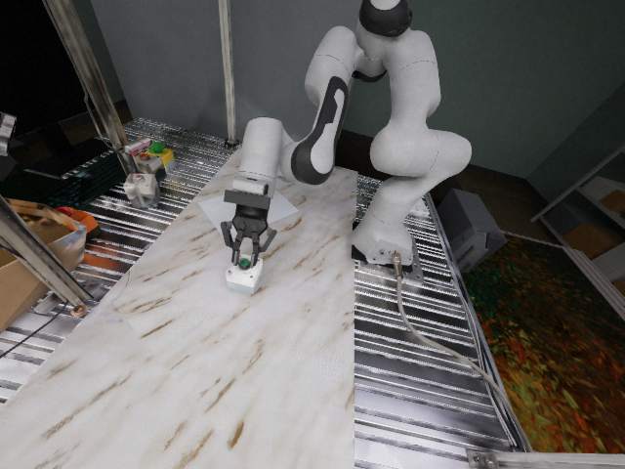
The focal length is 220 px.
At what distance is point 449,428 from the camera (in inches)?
19.32

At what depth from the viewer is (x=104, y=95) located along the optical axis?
1.915ft

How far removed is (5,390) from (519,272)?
5.340 feet

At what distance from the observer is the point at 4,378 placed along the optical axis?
400mm

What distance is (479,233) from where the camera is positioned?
0.810m

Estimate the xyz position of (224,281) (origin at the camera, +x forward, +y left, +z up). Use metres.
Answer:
(0.608, 0.241, -0.129)

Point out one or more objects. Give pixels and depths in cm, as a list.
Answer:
- light grey button box [143,184]: 68.8 cm
- yellow button box [163,152]: 83.7 cm
- white button box [237,277]: 54.1 cm
- grey case [461,222]: 89.6 cm

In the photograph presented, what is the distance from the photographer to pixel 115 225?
66.4cm

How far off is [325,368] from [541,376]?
0.716m

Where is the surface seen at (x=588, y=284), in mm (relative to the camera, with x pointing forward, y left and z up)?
(1069, -1321, -241)

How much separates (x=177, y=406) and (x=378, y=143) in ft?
2.189

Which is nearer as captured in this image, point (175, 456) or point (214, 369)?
point (175, 456)

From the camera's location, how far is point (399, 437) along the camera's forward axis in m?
0.454

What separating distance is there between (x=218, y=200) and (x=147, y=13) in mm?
804

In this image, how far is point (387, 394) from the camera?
20.19 inches

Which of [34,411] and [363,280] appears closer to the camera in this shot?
[34,411]

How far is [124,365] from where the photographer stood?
1.460 feet
